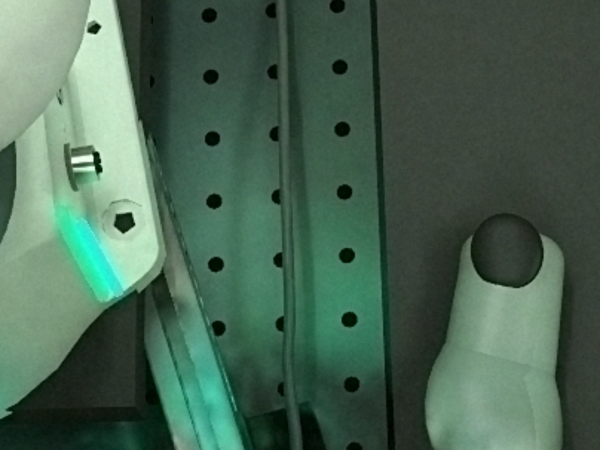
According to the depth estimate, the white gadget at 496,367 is 1.34 metres from the camera.
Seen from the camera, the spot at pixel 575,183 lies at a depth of 1.39 metres.
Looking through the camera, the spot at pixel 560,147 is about 1.40 metres away.
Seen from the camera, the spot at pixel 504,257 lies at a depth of 1.36 metres.
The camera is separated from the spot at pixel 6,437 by 1.39 metres.
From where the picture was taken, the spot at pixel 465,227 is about 1.40 metres away.
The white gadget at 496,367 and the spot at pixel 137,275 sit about 0.14 metres from each other.
